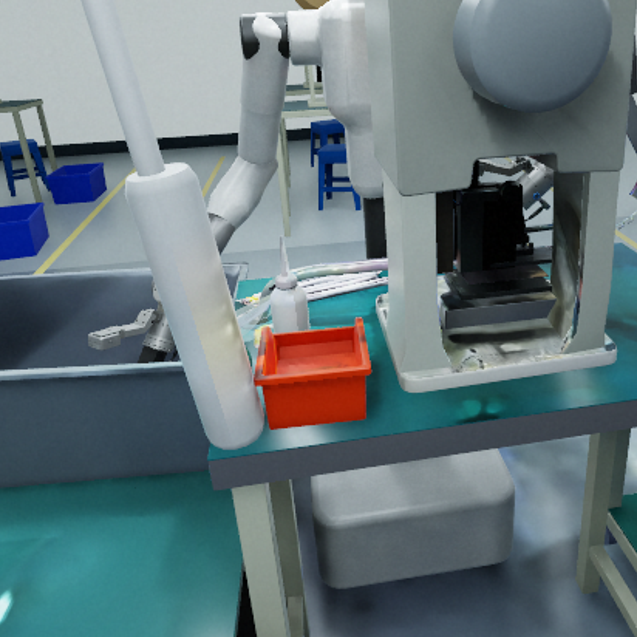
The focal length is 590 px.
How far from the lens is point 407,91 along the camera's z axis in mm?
622

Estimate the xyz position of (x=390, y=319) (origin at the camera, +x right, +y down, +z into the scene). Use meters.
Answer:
(0.109, -0.001, 0.877)

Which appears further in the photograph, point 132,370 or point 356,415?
point 132,370

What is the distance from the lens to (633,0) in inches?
22.97

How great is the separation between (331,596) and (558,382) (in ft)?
3.168

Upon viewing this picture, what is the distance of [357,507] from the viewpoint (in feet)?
4.540

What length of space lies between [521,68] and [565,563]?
1.335m

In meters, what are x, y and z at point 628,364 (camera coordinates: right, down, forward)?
(0.435, 0.064, 0.791)

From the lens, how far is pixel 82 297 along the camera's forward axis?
1.369m

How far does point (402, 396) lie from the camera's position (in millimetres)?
784

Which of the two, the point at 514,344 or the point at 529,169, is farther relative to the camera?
the point at 529,169

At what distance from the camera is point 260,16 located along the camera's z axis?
1.056 meters

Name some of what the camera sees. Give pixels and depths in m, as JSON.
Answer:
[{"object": "red parts tray", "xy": [294, 381], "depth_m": 0.711}, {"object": "crimping press", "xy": [450, 31], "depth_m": 0.594}, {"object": "white plastic squeeze bottle", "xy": [291, 294], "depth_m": 0.904}]

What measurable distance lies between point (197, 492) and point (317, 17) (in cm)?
86.3

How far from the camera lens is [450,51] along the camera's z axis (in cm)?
60.4

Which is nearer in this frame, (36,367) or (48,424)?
(48,424)

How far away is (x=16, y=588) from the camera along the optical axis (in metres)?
0.931

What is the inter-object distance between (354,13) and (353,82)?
0.120 metres
